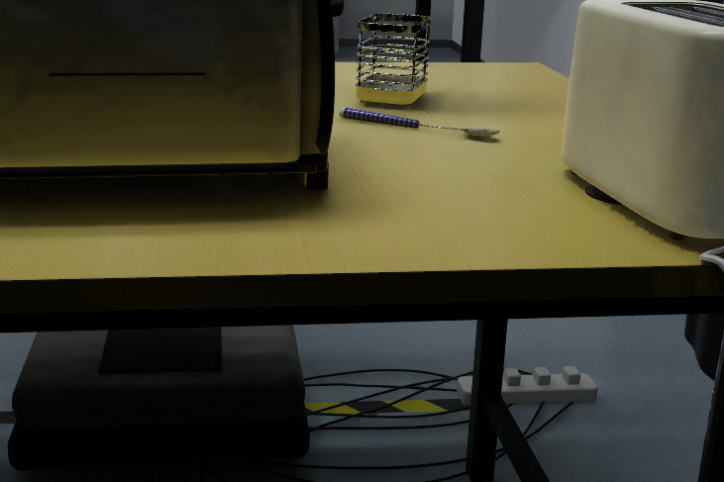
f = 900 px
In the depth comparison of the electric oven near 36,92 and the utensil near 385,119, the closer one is the electric oven.
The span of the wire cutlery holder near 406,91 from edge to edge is 88 mm.
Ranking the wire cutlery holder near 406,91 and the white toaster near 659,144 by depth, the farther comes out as the wire cutlery holder.
